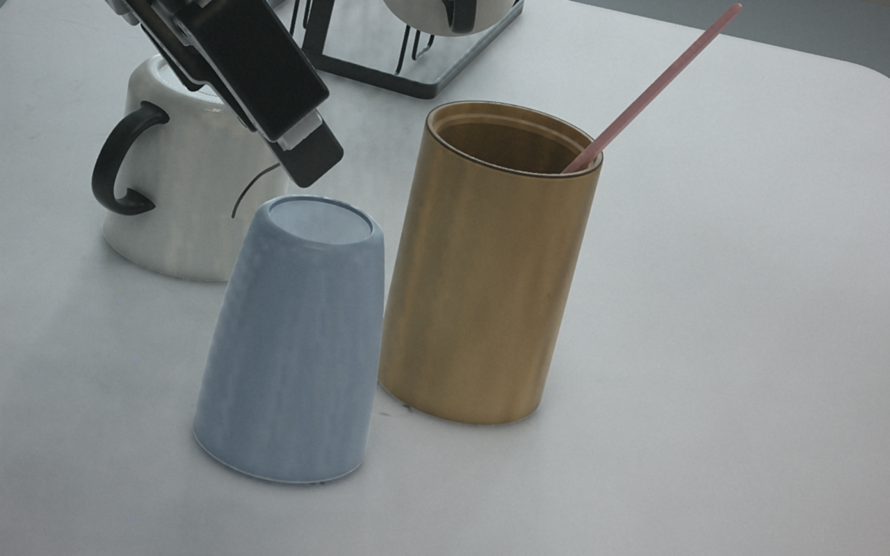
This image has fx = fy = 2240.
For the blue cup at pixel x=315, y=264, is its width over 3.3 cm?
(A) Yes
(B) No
(A)

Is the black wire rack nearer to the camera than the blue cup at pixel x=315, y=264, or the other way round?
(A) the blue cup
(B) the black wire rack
(A)

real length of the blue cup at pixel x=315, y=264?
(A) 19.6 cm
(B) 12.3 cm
(B)

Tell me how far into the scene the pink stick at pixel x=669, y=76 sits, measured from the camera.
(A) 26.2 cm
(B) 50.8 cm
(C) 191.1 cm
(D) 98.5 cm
(D)

